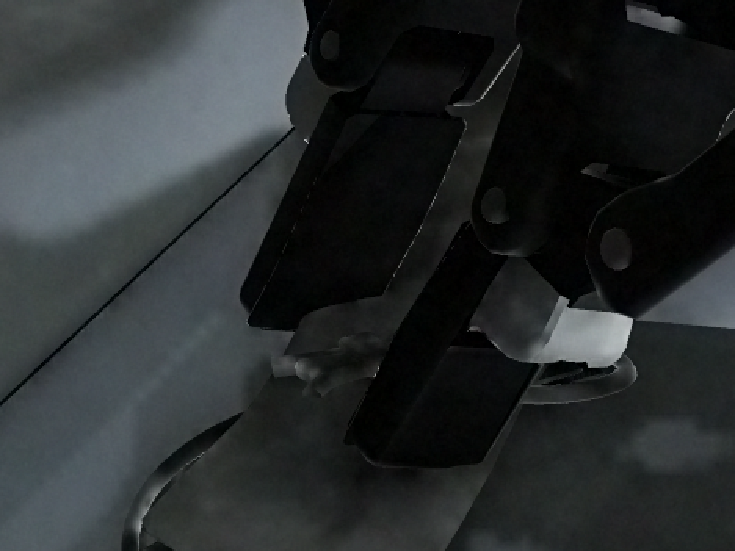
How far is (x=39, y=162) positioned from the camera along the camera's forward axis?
25.9 cm

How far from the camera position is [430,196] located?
0.259 m

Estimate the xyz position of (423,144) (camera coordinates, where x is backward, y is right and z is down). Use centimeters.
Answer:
(-25.2, 0.8, -1.9)

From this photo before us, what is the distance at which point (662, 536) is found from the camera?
0.252 m

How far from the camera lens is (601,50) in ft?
0.665

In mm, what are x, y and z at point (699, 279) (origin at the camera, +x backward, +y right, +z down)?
(-192, 37, 0)

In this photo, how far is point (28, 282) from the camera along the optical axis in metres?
0.268

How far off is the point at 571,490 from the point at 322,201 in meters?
0.057

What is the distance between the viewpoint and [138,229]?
0.958 feet

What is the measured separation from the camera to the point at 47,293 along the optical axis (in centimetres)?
27.4

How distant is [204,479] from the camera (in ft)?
0.775

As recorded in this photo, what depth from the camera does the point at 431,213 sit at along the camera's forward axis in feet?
0.915

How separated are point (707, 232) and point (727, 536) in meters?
0.077

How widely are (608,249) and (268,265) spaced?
0.227ft

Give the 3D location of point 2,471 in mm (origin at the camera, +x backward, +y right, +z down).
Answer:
(-261, -55, 30)
